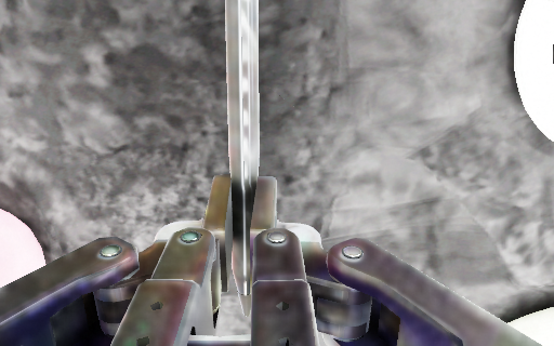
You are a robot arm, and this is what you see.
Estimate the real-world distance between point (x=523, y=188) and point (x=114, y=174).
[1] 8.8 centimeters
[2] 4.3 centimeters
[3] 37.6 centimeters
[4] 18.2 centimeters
4
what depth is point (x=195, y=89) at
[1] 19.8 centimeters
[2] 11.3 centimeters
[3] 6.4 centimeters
1
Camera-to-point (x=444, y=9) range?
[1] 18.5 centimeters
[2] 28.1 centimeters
1
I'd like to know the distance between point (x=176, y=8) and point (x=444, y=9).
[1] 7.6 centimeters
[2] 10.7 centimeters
2
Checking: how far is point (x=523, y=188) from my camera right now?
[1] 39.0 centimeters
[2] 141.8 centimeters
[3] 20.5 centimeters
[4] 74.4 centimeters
3
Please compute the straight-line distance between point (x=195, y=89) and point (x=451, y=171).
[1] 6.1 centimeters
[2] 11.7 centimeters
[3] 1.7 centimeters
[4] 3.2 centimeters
2
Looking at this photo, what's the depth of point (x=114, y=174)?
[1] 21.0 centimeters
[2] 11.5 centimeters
1
